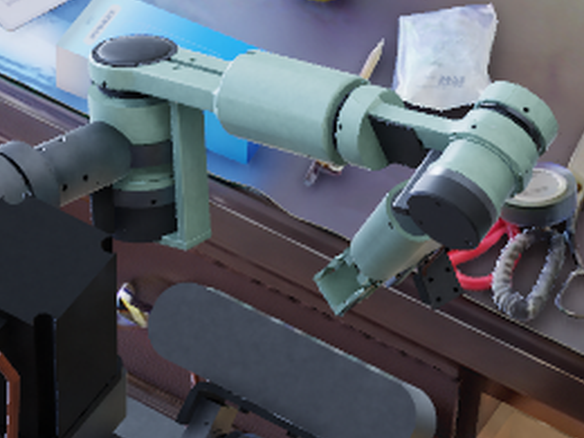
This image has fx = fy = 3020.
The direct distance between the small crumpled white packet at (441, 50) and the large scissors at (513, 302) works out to 0.26 m.
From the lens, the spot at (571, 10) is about 2.56 m away.
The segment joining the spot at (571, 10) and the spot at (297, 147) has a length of 0.59 m.
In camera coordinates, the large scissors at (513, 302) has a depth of 2.32 m.
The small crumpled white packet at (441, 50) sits 2.48 m from the camera.
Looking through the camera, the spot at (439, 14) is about 2.52 m away.
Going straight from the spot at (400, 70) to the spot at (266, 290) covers 0.21 m.
